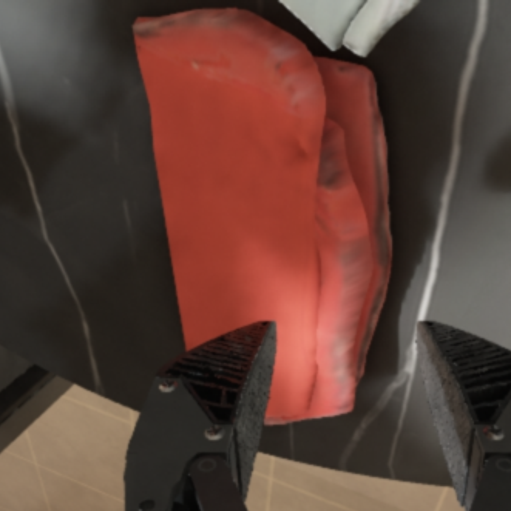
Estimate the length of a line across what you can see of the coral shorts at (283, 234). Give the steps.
Physical size ≈ 21.3 cm
Edges: (247, 11), (314, 418)
Apparent size = √((314 − 247)² + (418 − 11)²) = 412 px
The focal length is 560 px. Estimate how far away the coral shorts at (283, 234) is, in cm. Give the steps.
Distance from the camera = focal length × physical size / apparent size = 560 × 21.3 / 412 = 29.0 cm
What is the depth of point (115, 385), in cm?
45.7
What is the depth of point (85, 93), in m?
0.315
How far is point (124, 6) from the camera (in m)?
0.280
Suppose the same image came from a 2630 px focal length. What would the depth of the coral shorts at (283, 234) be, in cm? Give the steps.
Distance from the camera = focal length × physical size / apparent size = 2630 × 21.3 / 412 = 136.0 cm
